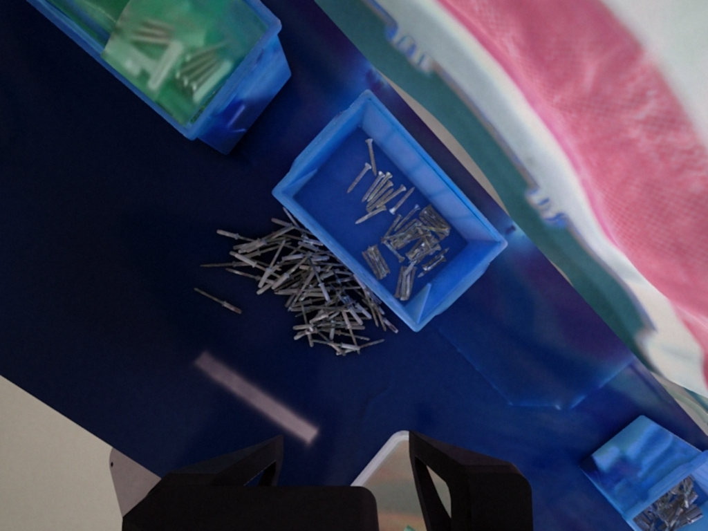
<question>If you stretched a string from the surface at column 194, row 400 straight to the blue bin at column 322, row 162, how long would it be? (in cm) Format: JSON</question>
<answer>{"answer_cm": 25.1}</answer>
<question>For the log: distance between the surface at column 162, row 283 and the surface at column 224, row 204? (in cm) Format: JSON</question>
<answer>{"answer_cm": 9.1}</answer>
<question>Which sits in front relative to the camera, the blue bin at column 322, row 162 or the surface at column 207, row 434? Format: JSON</question>
<answer>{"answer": "blue bin at column 322, row 162"}</answer>
<question>depth from camera for the surface at column 224, row 204
(in cm) Format: JSON</question>
<answer>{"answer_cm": 22.3}</answer>
<question>What distance is there between the surface at column 207, row 434 and the surface at column 180, row 115? (in cm) Format: JSON</question>
<answer>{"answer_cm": 27.7}</answer>
